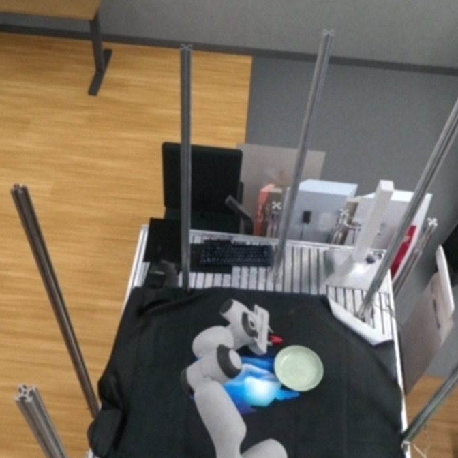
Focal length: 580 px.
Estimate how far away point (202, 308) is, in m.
2.58
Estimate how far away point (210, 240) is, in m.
2.81
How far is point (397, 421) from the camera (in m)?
2.28
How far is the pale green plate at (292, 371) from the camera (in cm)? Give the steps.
Physical span ≈ 19.9 cm
Opposite edges: (273, 368), (322, 368)
Span in the image = 322 - 273 = 49 px
Depth = focal length × physical span / span in the image = 580 × 19.9 / 49 = 235.6 cm
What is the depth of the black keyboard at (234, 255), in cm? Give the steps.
Physical span ≈ 34.4 cm
Opposite edges: (200, 255), (273, 255)
Span in the image = 273 - 200 = 73 px
Depth = focal length × physical span / span in the image = 580 × 34.4 / 73 = 273.3 cm
